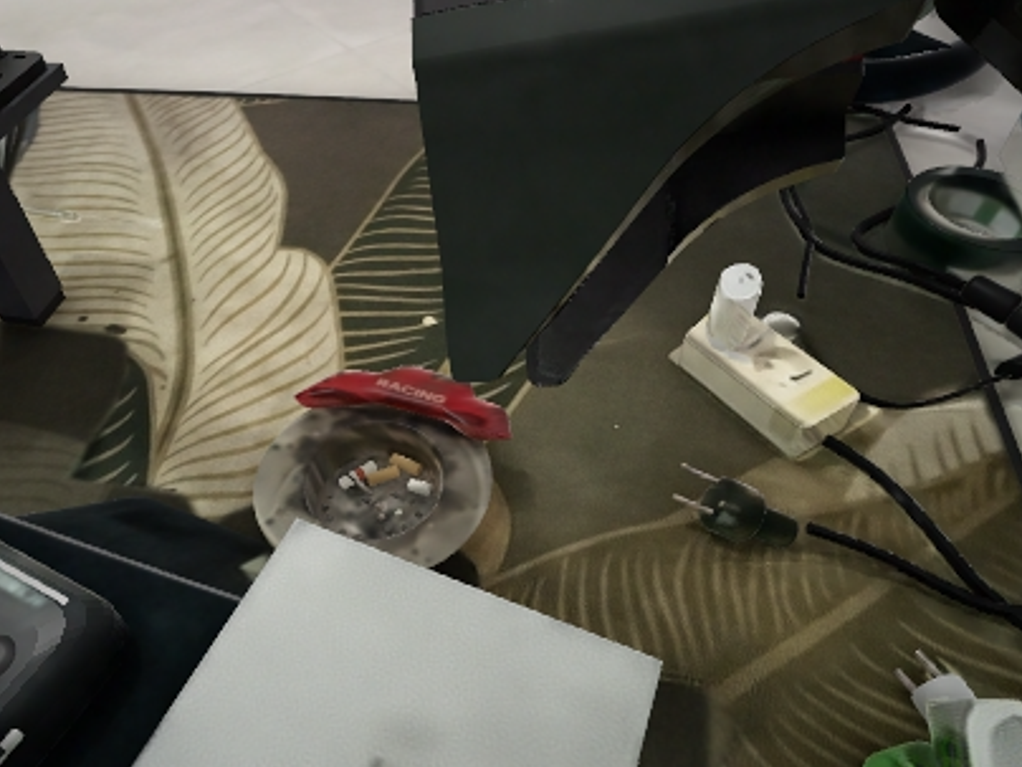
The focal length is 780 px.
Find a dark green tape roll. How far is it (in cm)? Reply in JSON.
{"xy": [929, 231], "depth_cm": 60.3}
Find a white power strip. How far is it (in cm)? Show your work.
Location: (742, 380)
Opposite edges: (738, 417), (791, 344)
Span in the image = √((791 − 738)² + (417 − 344)²) = 90 px
True span ≈ 6.4 cm
Distance from the camera = focal length × true span / span in the image = 780 × 6.4 / 90 = 55.5 cm
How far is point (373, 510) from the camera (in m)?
0.485
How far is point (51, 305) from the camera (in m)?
0.647
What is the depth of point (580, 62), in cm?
16.1
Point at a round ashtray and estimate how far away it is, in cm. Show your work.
Location: (297, 479)
Opposite edges: (268, 447), (493, 477)
Span in the image = √((493 − 268)² + (477 − 447)²) = 227 px
True span ≈ 14.0 cm
Distance from the camera = focal length × true span / span in the image = 780 × 14.0 / 227 = 48.1 cm
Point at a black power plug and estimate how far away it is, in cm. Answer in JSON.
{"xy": [732, 505], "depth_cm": 45.2}
